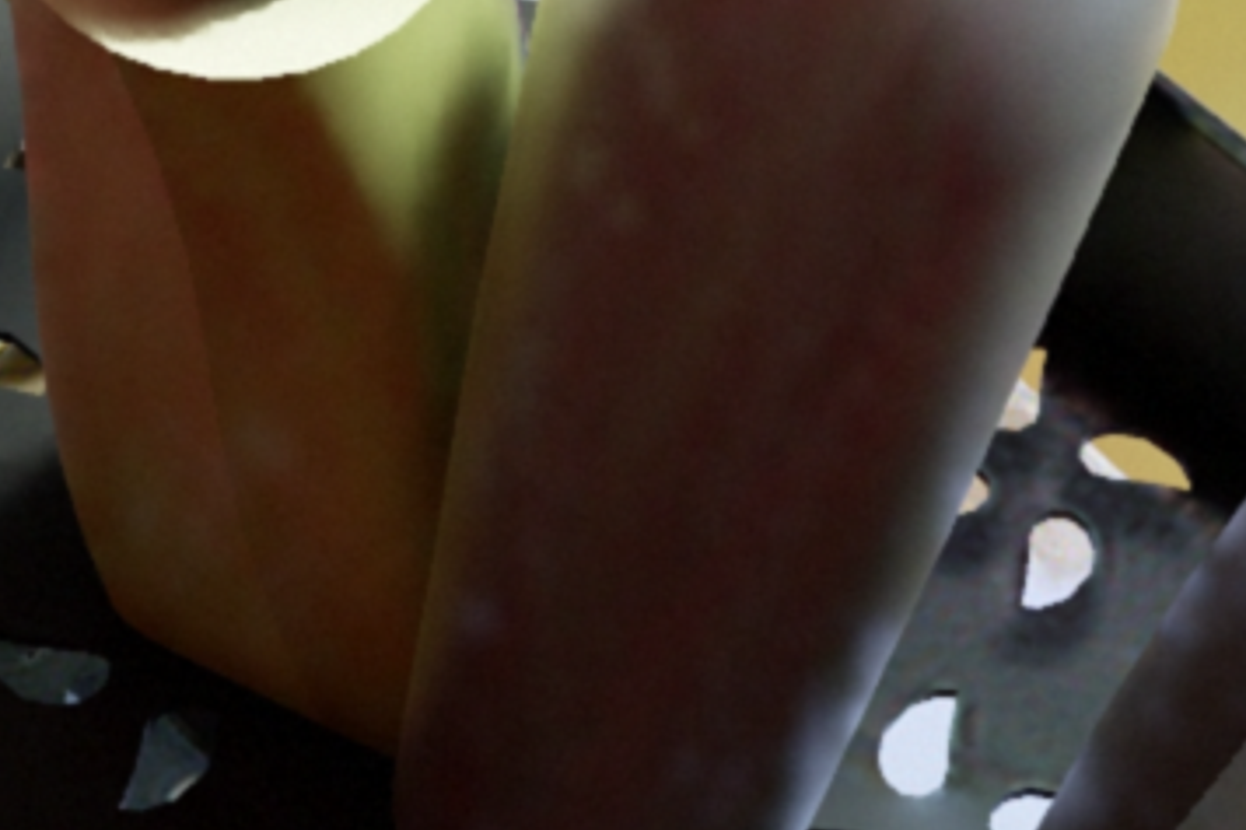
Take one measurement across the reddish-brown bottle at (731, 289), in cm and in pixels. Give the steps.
Actual size ≈ 2.5 cm
Endpoints: (490, 240), (1032, 350)
Apparent size = √((1032 − 490)² + (350 − 240)²) = 553 px
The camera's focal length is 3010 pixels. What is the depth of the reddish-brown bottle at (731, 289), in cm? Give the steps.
Depth = focal length × actual size / apparent size = 3010 × 2.5 / 553 = 13.6 cm
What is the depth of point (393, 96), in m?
0.13
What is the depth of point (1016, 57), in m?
0.10
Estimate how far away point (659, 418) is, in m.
0.12
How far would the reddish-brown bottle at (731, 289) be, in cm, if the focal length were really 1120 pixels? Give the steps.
Depth = focal length × actual size / apparent size = 1120 × 2.5 / 553 = 5.1 cm
